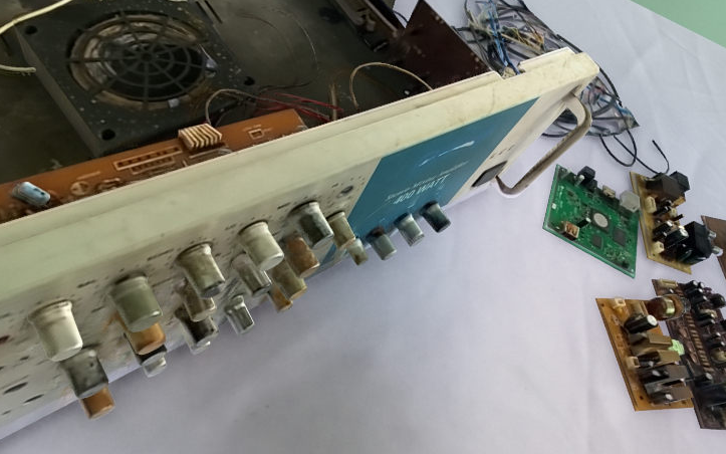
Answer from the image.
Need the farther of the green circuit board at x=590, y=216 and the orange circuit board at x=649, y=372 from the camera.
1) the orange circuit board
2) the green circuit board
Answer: 2) the green circuit board
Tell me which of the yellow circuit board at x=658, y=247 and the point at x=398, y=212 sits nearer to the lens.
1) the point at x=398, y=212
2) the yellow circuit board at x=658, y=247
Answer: 1) the point at x=398, y=212
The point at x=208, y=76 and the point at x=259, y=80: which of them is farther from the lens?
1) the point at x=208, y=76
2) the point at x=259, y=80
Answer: 2) the point at x=259, y=80
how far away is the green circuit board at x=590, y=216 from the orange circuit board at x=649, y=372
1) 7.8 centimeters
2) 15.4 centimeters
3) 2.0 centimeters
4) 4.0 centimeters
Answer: 2) 15.4 centimeters
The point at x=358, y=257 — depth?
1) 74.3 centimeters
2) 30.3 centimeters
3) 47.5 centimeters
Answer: 2) 30.3 centimeters
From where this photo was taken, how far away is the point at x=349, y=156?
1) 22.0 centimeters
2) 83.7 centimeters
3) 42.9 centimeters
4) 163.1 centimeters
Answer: 1) 22.0 centimeters
